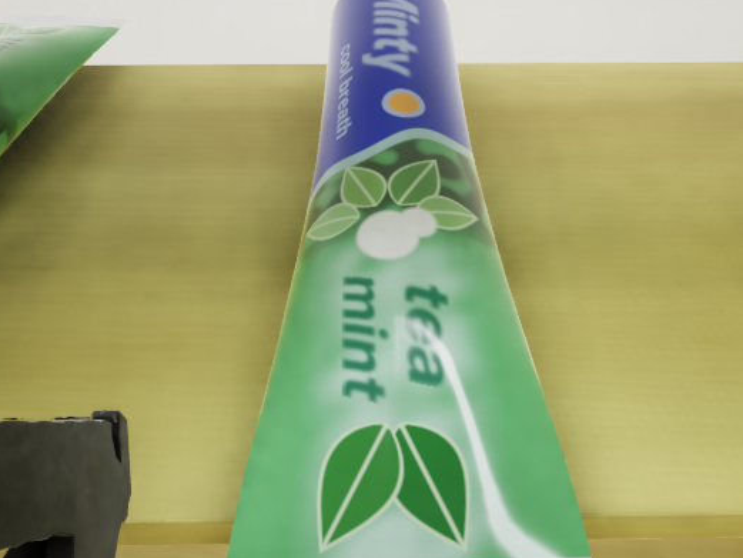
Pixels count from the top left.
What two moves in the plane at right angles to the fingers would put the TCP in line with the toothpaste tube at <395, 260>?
Left 0.7 cm and up 1.2 cm.

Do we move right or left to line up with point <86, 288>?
Left.

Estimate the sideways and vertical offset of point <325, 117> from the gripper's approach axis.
Left 2.2 cm and up 3.5 cm.

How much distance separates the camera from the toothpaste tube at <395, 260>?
12.3 cm.

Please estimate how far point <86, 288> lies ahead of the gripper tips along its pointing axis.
7.9 cm.

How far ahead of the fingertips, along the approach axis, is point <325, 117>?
9.6 cm.

